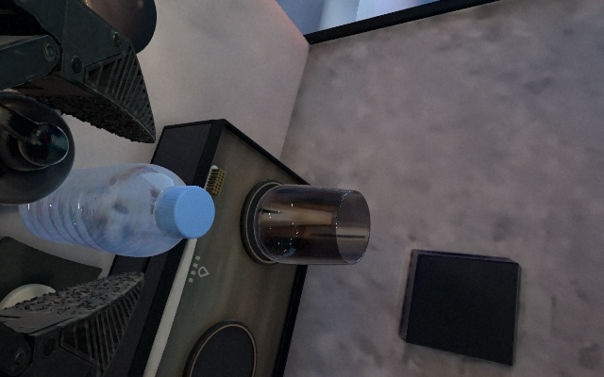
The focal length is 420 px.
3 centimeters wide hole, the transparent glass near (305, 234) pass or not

No

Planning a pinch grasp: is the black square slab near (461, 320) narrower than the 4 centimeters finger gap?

No

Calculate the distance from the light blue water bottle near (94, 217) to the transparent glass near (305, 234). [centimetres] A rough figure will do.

18 centimeters

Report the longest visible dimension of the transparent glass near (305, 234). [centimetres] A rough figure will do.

11 centimeters

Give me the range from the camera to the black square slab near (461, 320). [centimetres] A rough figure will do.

37 centimeters

